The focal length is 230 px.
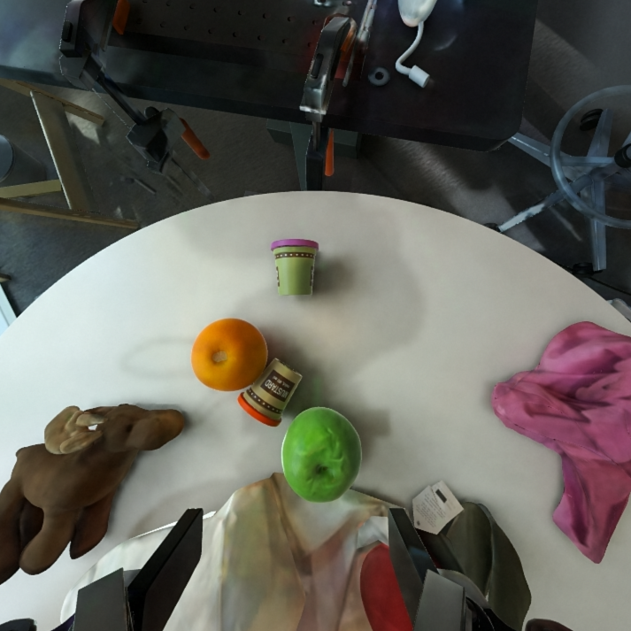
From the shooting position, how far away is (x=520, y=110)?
0.222 metres

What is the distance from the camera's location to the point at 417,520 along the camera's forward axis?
0.237 meters

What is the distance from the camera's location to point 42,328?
28.7 centimetres

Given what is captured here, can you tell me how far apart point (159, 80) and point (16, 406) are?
414mm

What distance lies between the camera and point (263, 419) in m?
0.216

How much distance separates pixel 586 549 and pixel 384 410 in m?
0.221

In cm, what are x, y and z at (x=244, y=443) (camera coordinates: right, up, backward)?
(-8.2, -15.0, -26.5)

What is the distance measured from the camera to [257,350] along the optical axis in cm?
22.8

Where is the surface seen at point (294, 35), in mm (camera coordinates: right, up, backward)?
(-21, 274, -226)

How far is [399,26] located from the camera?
235mm

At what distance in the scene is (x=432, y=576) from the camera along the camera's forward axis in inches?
2.52

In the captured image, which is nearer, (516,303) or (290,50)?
(290,50)

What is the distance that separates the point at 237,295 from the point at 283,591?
0.270 meters

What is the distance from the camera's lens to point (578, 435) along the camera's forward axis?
0.637 ft

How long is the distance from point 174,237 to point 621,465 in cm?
48.7

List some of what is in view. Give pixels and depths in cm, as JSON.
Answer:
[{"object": "pink cloth", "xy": [583, 387], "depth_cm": 22.5}, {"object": "brown plush toy", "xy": [67, 507], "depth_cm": 21.8}, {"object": "tall stool", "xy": [602, 174], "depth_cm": 84.3}, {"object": "orange", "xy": [215, 361], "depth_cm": 21.3}, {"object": "green container", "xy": [296, 267], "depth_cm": 23.3}, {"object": "green toy fruit", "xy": [333, 443], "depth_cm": 19.7}]

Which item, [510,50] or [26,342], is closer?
[510,50]

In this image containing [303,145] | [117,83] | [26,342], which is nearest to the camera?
[117,83]
